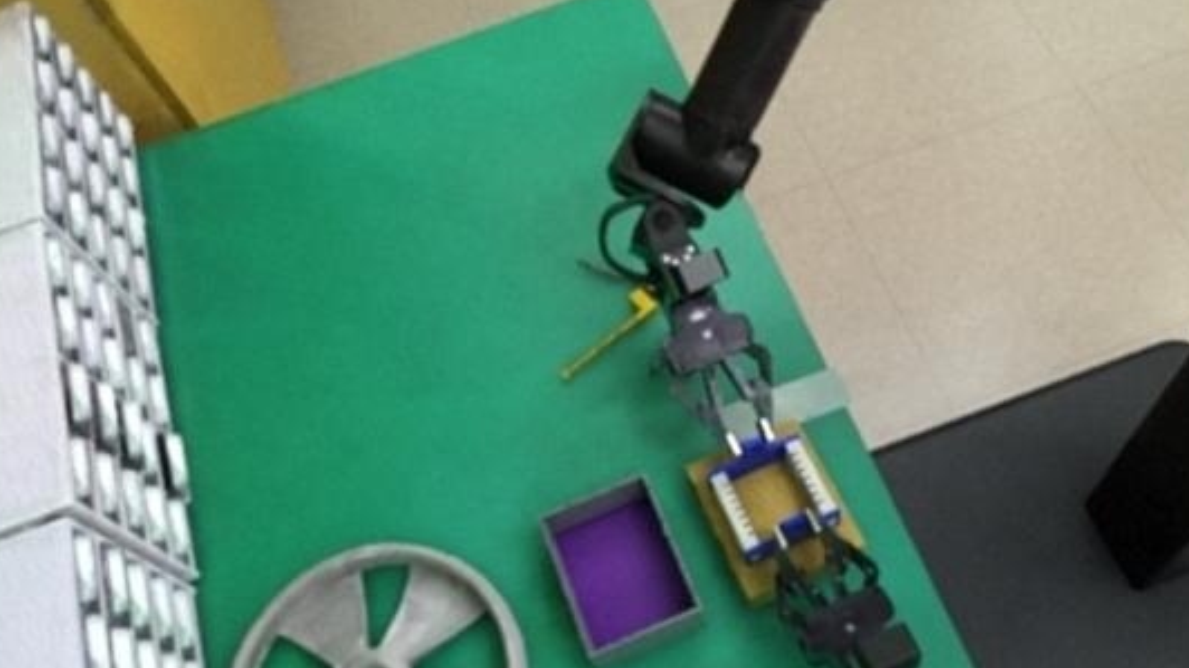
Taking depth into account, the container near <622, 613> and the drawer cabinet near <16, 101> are 33.5 inches apart.
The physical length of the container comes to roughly 6.4 inches.
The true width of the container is 4.5 inches.
